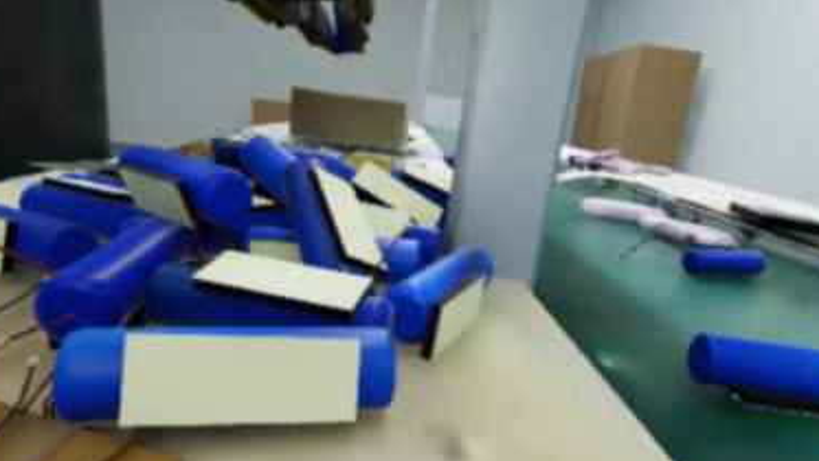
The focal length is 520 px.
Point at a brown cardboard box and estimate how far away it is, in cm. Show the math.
Position in the image: (341, 119)
Endpoints: (290, 111), (408, 128)
Span in pixels = sqrt((408 - 290)^2 + (128 - 111)^2) = 119 px
True span: about 16.1 cm
Depth = focal length * true span / span in pixels = 520 * 16.1 / 119 = 70.4 cm
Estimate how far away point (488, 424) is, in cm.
12.6
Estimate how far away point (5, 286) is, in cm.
16.7
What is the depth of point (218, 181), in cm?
17.3
